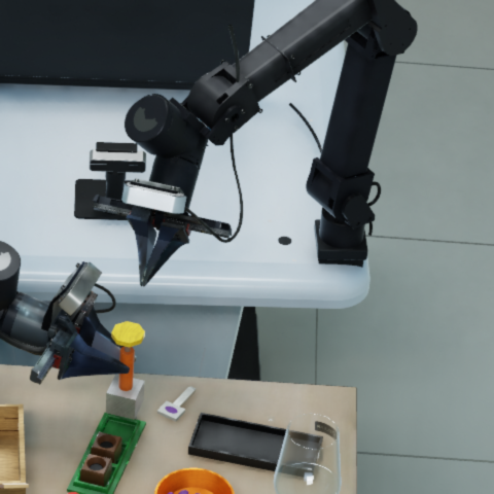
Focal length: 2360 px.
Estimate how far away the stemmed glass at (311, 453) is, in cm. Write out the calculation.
Real span ~ 6.7 cm
Edge pixels: (279, 453), (339, 453)
Span in pixels = 339 - 279 = 60 px
Distance = focal length * real span / span in pixels = 2360 * 6.7 / 60 = 263.5 cm
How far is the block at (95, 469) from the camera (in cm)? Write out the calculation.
Real span ~ 3.7 cm
Edge pixels: (92, 484), (99, 455)
Span in pixels = sqrt((99 - 92)**2 + (484 - 455)**2) = 30 px
Distance = focal length * real span / span in pixels = 2360 * 3.7 / 30 = 291.1 cm
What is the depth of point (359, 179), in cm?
312.8
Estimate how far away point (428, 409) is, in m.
4.115
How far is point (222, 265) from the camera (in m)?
3.199
